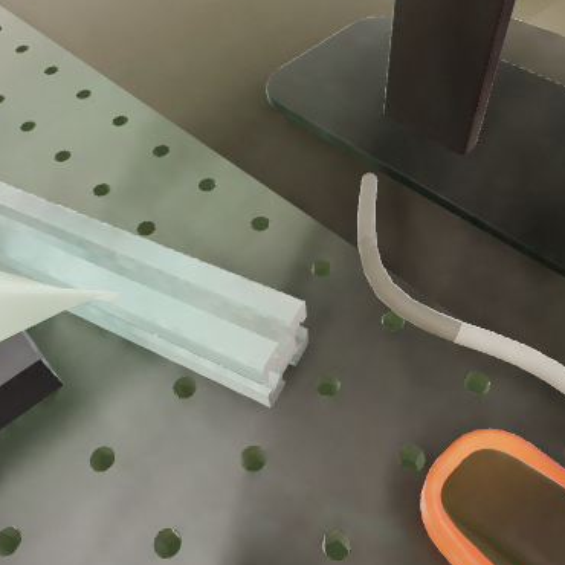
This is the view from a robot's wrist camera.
The camera's distance to the spot at x=542, y=358 comes out to 10.8 cm.
The vector from the spot at x=374, y=180 to the spot at x=518, y=345 has a length of 6.8 cm.
The spot at x=518, y=345 is at a depth of 10.9 cm.
The z-distance from the camera to the spot at x=2, y=388 is 10.3 cm.
A straight line from the spot at x=2, y=388 to the spot at x=5, y=394 would be 0.2 cm long.
Measured from the camera, the spot at x=5, y=394 is 10.5 cm away.
